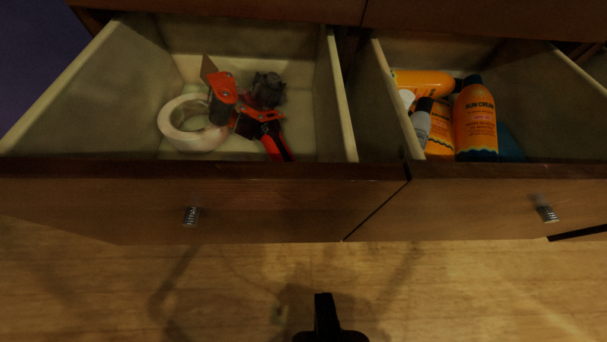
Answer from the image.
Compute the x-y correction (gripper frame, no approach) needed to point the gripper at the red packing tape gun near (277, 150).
5.3 centimetres to the left / 12.9 centimetres up.
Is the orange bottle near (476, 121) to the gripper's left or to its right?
Right.
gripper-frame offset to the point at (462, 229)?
21.2 centimetres to the right / 1.3 centimetres up / 16.1 centimetres forward.
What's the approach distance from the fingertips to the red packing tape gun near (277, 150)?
18.7 centimetres.
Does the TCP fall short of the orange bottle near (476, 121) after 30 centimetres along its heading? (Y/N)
N.
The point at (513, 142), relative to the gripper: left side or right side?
Right.
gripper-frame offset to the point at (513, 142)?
35.6 centimetres to the right / 15.0 centimetres up / 22.2 centimetres forward.
